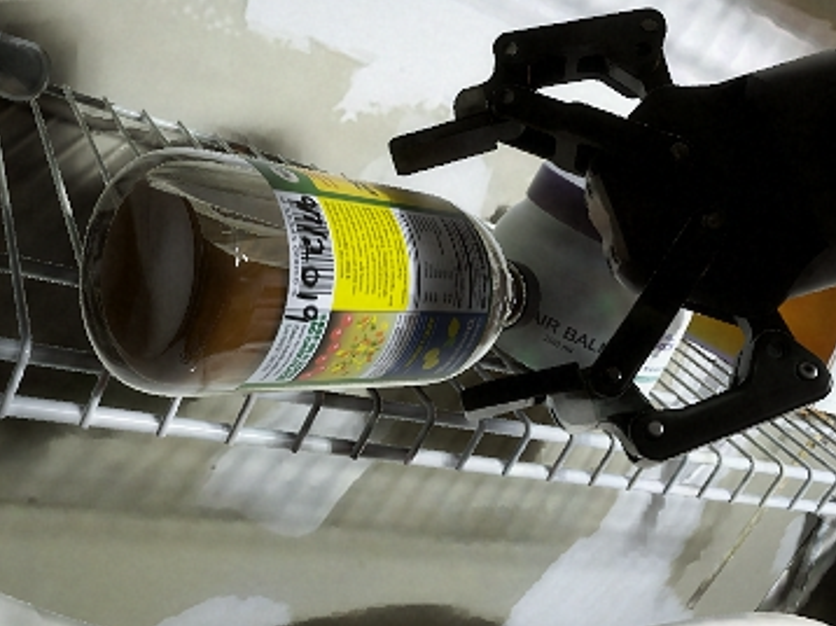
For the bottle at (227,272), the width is 6.5 cm.
